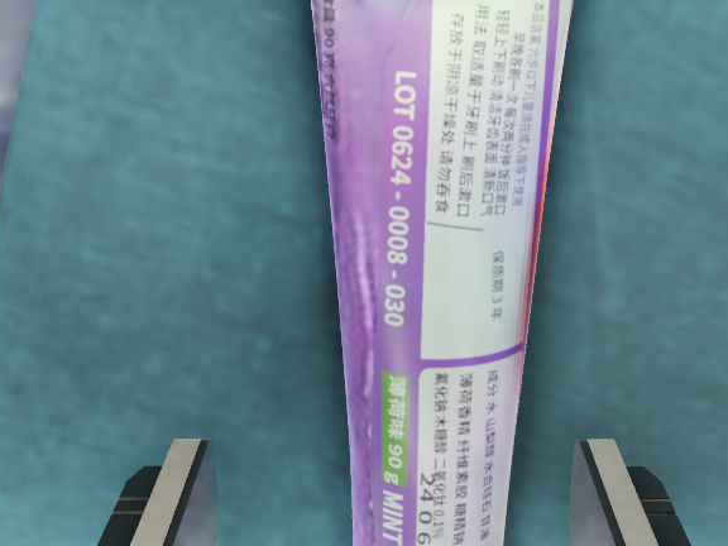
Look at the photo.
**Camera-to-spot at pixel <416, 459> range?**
~7.7 inches

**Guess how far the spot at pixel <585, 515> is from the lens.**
~7.0 inches

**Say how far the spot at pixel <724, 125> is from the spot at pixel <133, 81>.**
~4.6 inches

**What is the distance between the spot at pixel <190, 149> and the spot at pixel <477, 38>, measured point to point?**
~2.4 inches

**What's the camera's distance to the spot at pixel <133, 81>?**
~7.8 inches

